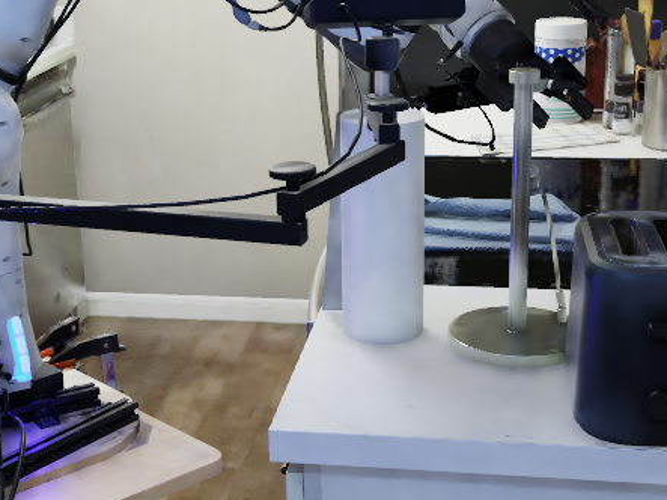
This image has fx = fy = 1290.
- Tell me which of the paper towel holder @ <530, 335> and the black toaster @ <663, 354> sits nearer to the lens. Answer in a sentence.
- Between the paper towel holder @ <530, 335> and the black toaster @ <663, 354>, the one closer to the camera is the black toaster.
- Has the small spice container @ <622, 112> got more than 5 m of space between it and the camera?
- no
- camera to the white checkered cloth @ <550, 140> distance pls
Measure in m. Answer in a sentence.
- Seen from the camera, the white checkered cloth @ <550, 140> lies at a depth of 2.61 m.
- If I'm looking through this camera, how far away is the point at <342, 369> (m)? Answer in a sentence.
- The depth of the point at <342, 369> is 1.54 m.
